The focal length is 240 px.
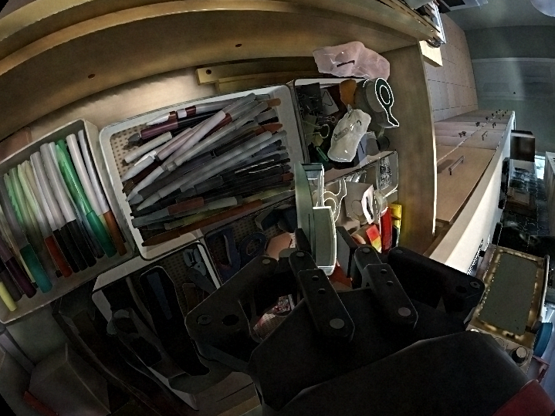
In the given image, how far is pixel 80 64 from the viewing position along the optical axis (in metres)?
0.116

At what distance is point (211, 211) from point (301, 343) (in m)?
0.214

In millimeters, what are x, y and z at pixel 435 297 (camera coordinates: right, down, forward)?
(86, 50, 102)

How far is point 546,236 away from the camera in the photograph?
596 mm

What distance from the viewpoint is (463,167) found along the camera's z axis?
0.636 m

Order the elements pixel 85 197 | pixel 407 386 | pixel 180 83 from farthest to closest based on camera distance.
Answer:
pixel 180 83 → pixel 85 197 → pixel 407 386

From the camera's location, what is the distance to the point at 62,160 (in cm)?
16.2

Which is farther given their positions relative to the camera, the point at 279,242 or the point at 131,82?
the point at 279,242

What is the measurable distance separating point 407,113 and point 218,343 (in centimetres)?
44.0

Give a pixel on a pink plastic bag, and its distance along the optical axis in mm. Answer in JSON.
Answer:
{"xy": [372, 68], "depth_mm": 312}

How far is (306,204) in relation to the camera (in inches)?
5.59

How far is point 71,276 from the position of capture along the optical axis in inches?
7.60

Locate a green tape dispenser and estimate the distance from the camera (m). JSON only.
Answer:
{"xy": [309, 199], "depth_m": 0.130}

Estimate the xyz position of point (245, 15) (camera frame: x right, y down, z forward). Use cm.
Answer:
(-2.7, -15.9, 14.8)

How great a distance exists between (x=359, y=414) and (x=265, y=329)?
405 mm

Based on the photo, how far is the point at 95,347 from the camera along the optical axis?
179mm

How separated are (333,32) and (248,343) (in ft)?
1.007

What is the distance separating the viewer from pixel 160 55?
0.177 meters
